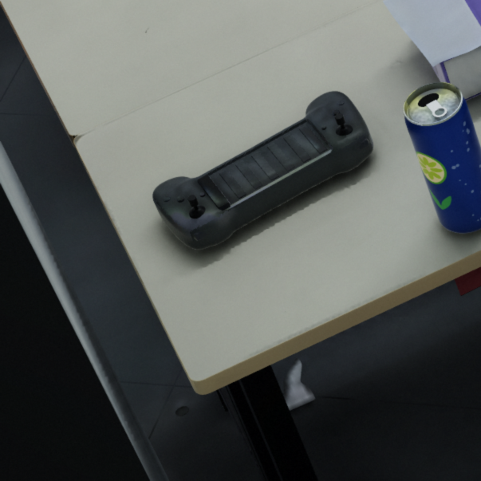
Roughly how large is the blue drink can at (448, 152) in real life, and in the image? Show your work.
Physical span ≈ 14.9 cm
Opposite edges: (426, 84), (475, 231)
Span in the image = √((475 − 426)² + (231 − 84)²) = 155 px
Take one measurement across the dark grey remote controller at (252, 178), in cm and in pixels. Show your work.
Physical span ≈ 21.4 cm
Opposite edges: (167, 225), (362, 118)
Span in the image = √((362 − 167)² + (225 − 118)²) = 222 px
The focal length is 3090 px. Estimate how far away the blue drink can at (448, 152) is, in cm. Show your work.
Depth = focal length × physical span ÷ span in the image = 3090 × 14.9 ÷ 155 = 297.0 cm
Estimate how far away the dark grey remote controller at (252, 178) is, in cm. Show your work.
Depth = focal length × physical span ÷ span in the image = 3090 × 21.4 ÷ 222 = 297.9 cm
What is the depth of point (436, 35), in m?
2.990
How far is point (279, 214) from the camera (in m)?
2.949
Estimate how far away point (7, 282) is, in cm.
263.6
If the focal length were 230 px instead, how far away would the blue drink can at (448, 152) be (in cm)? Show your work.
Depth = focal length × physical span ÷ span in the image = 230 × 14.9 ÷ 155 = 22.1 cm
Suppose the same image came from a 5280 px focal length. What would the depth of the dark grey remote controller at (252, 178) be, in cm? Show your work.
Depth = focal length × physical span ÷ span in the image = 5280 × 21.4 ÷ 222 = 509.0 cm
